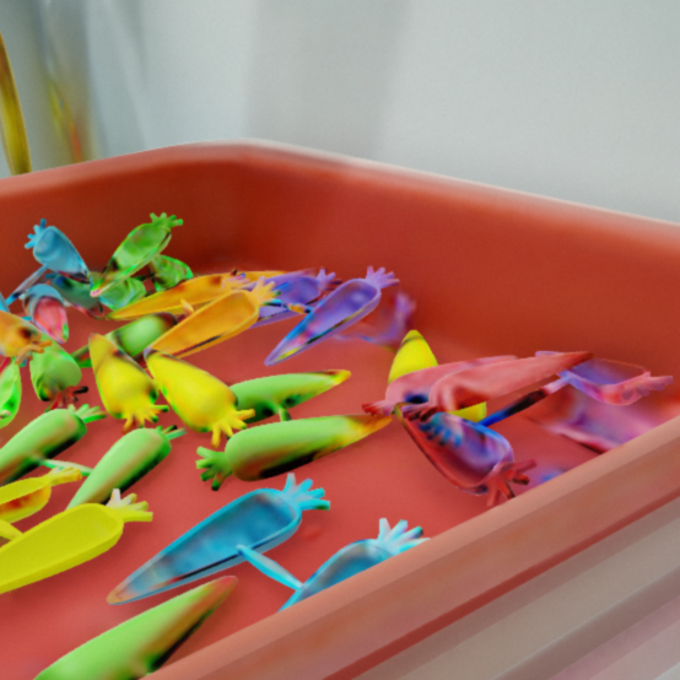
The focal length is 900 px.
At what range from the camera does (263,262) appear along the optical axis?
0.324m

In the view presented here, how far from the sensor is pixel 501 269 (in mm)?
224

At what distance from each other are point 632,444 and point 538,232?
11.5 centimetres

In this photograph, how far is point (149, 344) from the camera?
0.247 m

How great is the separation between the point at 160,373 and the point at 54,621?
0.079 m

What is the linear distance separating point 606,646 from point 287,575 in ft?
0.174

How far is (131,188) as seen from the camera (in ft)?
1.064

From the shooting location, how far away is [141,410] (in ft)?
0.712

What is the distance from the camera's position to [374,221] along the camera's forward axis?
26.7 centimetres

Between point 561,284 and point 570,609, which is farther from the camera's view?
point 561,284

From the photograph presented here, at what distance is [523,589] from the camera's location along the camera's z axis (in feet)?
0.349

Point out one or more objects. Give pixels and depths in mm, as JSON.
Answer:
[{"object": "yellow toy carrot", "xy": [123, 386], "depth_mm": 218}, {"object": "pink toy carrot", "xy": [478, 386], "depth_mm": 179}]

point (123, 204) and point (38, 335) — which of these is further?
point (123, 204)

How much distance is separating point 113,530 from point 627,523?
9.8 cm

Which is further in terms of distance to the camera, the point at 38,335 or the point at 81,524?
the point at 38,335

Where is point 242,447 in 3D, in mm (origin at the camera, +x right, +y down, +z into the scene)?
(-21, 23, 190)

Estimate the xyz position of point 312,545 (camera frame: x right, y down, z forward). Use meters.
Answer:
(-0.005, 0.038, 0.168)

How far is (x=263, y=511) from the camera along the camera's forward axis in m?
0.174
